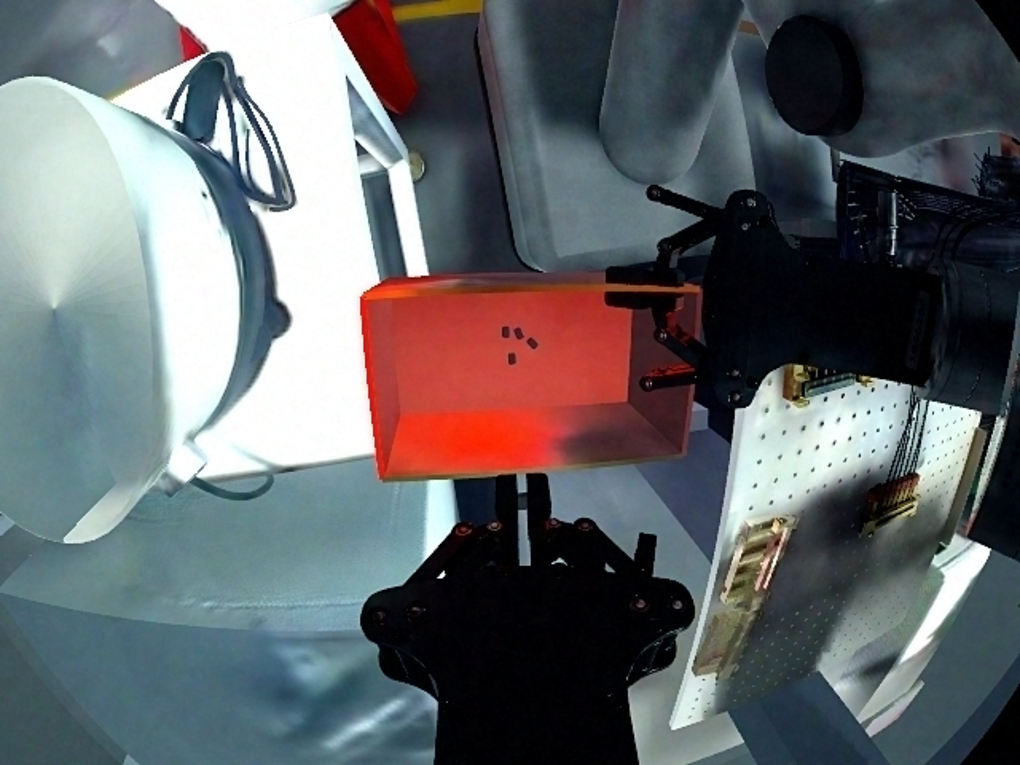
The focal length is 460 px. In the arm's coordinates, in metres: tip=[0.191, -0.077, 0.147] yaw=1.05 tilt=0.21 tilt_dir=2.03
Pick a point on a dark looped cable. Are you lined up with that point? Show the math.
Dark looped cable: pixel (198, 101)
Going straight down, the gripper lands at: (492, 388)
Offset right in the image ≈ -0.202 m
Offset up in the image ≈ 0.218 m
Image right, in the arm's axes = (cos(yaw), sin(yaw)) = (cos(1.05), sin(1.05)) = (0.498, 0.867)
Image up, in the arm's axes = (-sin(yaw), cos(yaw)) = (-0.867, 0.498)
Move = offset right × image right + offset up × image up = -0.202 × (0.498, 0.867) + 0.218 × (-0.867, 0.498) = (-0.290, -0.067) m
Goal = tip + move = (0.191, -0.077) + (-0.290, -0.067) = (-0.099, -0.144) m
Distance to move = √((-0.290)² + (-0.067)²) = 0.298 m
Lined up (within 0.02 m)? 0.298 ≥ 0.02, so no
